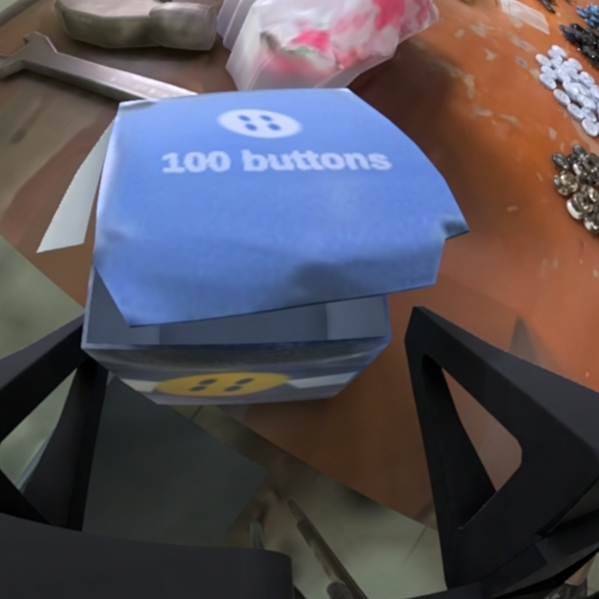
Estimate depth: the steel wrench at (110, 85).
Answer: 17.8 cm.
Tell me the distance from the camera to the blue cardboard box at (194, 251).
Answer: 6.9 cm.
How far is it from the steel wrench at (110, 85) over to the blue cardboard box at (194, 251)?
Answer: 16.9 cm.
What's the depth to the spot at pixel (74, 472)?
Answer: 8.7 cm.
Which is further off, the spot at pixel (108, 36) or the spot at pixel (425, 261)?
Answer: The spot at pixel (108, 36).
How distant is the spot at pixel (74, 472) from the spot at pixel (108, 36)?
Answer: 22.8 cm.
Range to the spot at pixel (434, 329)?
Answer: 10.3 cm.
